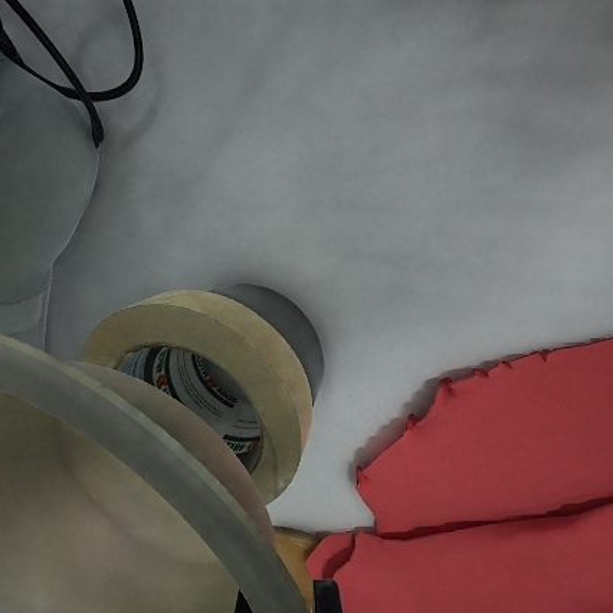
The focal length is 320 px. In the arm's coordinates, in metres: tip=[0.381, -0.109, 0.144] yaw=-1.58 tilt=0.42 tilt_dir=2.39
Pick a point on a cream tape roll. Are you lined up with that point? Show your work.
Cream tape roll: at (262, 354)
Where the gripper would land: (348, 379)
Gap right in the image ≈ -0.027 m
Gap up in the image ≈ 0.049 m
Image right, in the arm's axes = (cos(yaw), sin(yaw)) = (cos(-1.58), sin(-1.58)) = (-0.009, -1.000)
Image up, in the arm's axes = (-sin(yaw), cos(yaw)) = (1.000, -0.009)
Move = gap right · image right + gap up · image up = -0.027 · (-0.009, -1.000) + 0.049 · (1.000, -0.009) = (0.049, 0.027) m
Goal = tip + move = (0.381, -0.109) + (0.049, 0.027) = (0.430, -0.082) m
Length of the move = √(0.049² + 0.027²) = 0.056 m
Lined up (within 0.02 m)? 0.056 ≥ 0.02, so no
